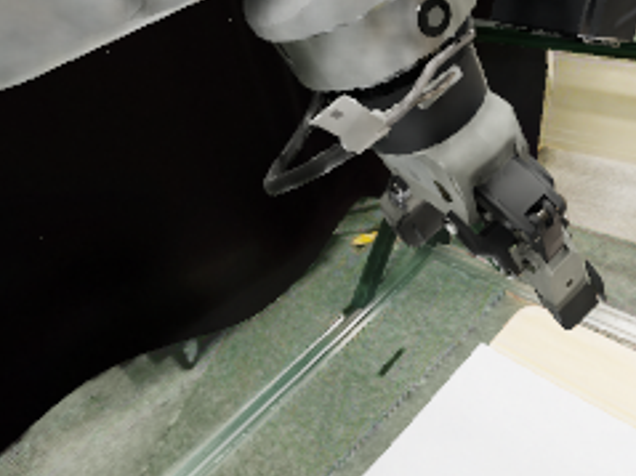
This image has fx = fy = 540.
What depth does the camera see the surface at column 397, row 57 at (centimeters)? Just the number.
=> 16.3
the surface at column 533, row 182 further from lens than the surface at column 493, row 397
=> No.
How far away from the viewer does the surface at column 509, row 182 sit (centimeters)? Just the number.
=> 19.9
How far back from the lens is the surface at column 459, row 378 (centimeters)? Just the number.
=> 53.2
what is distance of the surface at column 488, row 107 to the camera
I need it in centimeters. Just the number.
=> 19.4
